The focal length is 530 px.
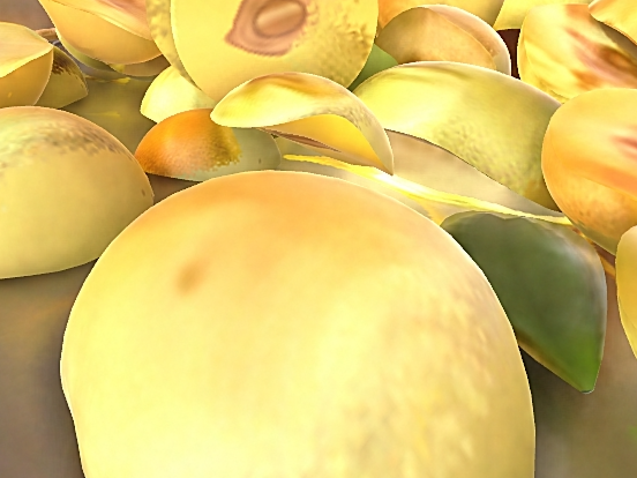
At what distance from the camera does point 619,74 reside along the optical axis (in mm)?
193

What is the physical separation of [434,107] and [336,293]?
111mm

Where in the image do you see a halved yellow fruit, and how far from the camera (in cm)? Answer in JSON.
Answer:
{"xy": [327, 9], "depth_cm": 16.0}

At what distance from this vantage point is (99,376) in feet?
0.23

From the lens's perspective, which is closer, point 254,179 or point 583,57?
point 254,179

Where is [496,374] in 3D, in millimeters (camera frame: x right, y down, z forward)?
(23, 17, 76)

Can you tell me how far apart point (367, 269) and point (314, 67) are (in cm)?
11.7

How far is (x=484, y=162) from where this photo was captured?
16.2 cm

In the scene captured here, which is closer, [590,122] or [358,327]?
[358,327]

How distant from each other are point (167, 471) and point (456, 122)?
13.0 cm

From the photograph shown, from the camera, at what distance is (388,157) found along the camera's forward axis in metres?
0.14

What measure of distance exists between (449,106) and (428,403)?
0.372 ft

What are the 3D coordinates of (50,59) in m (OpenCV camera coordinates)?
(-0.094, -0.062, 0.169)

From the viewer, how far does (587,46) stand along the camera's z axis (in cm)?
19.6

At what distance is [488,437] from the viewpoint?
7.3 centimetres

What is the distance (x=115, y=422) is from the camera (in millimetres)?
67

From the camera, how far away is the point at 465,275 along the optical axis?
0.267ft

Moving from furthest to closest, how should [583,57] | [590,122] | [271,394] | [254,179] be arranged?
[583,57], [590,122], [254,179], [271,394]
